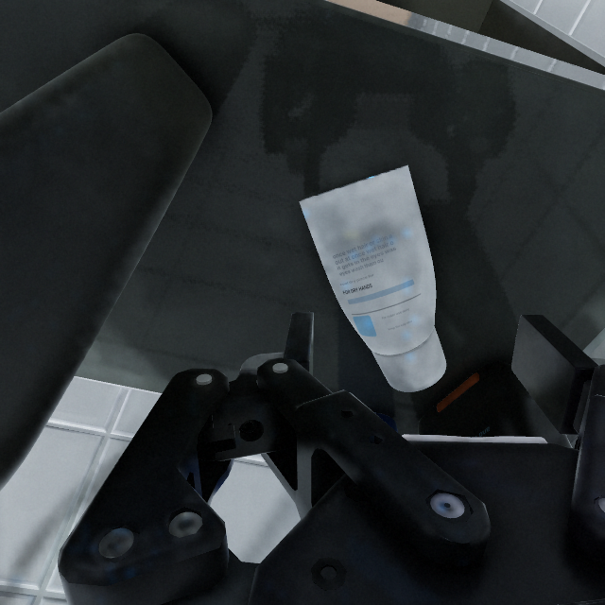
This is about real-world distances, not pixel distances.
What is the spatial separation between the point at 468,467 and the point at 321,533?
0.104 feet

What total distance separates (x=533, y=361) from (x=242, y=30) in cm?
13.8

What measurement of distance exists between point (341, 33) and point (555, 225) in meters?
0.11

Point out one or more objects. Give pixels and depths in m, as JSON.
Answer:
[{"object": "small white tube", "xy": [366, 284], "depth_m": 0.193}]

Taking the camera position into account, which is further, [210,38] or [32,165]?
[210,38]

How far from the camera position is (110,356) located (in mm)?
253

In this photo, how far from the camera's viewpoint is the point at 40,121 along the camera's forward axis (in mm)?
92

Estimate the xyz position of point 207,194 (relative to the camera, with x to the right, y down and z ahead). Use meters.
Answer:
(-0.037, -0.043, 0.188)

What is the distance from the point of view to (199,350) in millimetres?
247

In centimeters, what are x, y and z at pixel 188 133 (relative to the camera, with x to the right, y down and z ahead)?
(-3.3, -4.9, 13.7)

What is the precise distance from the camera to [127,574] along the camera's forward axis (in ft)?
0.22

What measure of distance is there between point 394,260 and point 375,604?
0.14m

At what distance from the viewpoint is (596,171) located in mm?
175

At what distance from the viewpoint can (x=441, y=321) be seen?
226 millimetres

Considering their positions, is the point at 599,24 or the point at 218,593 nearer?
the point at 218,593

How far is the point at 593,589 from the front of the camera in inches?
2.59

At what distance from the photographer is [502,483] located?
8.5cm

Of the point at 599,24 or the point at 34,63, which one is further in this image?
the point at 599,24
